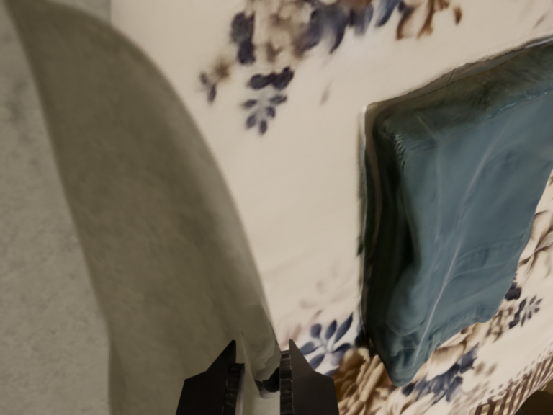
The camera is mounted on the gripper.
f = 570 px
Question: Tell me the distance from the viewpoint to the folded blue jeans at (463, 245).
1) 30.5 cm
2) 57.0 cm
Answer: 2) 57.0 cm

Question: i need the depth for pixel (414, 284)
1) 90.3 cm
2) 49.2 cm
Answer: 2) 49.2 cm

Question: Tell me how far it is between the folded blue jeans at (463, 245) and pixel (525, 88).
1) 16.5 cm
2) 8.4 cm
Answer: 1) 16.5 cm

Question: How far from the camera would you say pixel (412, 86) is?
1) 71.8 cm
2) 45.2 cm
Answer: 2) 45.2 cm

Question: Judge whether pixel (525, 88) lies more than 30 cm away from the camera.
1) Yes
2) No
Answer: 1) Yes

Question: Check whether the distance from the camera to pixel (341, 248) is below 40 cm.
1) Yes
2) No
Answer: 2) No

